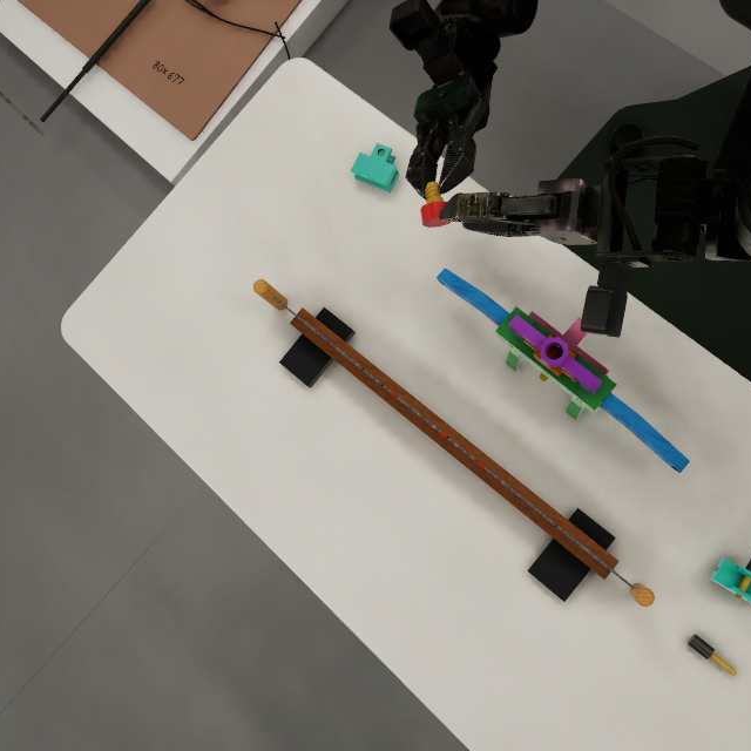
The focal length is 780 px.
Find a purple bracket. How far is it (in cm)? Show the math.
Pixel: (570, 367)
Edges: (516, 315), (595, 391)
Size in the image = √((595 − 516)² + (391 − 315)²) = 110 px
Real size ≈ 13.4 cm
Depth = focal length × real size ÷ size in the image = 780 × 13.4 ÷ 110 = 95.0 cm
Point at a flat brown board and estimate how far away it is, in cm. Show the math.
Pixel: (171, 53)
Edges: (144, 103), (213, 17)
Size in the image = √((213 − 144)² + (103 − 17)²) = 110 px
Real size ≈ 30.2 cm
Depth = focal length × real size ÷ size in the image = 780 × 30.2 ÷ 110 = 214.1 cm
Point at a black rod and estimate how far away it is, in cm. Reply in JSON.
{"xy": [99, 52], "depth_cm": 216.0}
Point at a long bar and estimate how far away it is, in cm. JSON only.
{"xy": [326, 344], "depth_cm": 112.4}
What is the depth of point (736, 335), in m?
1.477
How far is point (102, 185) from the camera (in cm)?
223.9
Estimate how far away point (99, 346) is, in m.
1.237
